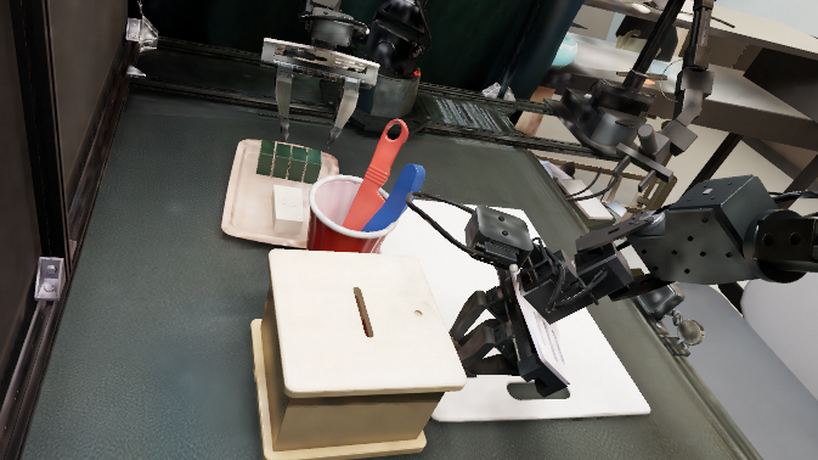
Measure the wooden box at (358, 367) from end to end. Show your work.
Real size ≈ 18.3 cm
Edges: (348, 251), (367, 457)
Size in pixels = √((367 − 348)² + (457 − 251)²) = 207 px
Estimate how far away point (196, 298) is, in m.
0.574
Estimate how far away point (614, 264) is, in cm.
44.3
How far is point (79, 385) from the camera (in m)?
0.469
